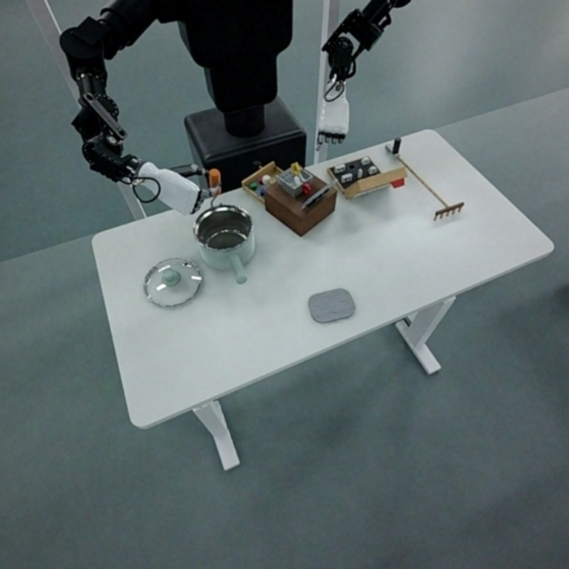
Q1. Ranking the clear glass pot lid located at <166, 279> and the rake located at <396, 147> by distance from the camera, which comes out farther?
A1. rake

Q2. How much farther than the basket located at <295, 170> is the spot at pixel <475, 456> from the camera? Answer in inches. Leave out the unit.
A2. 18.2

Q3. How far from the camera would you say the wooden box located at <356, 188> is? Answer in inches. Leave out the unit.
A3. 43.3

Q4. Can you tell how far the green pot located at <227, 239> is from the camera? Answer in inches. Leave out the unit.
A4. 43.6

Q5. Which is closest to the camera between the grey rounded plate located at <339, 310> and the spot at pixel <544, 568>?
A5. grey rounded plate located at <339, 310>

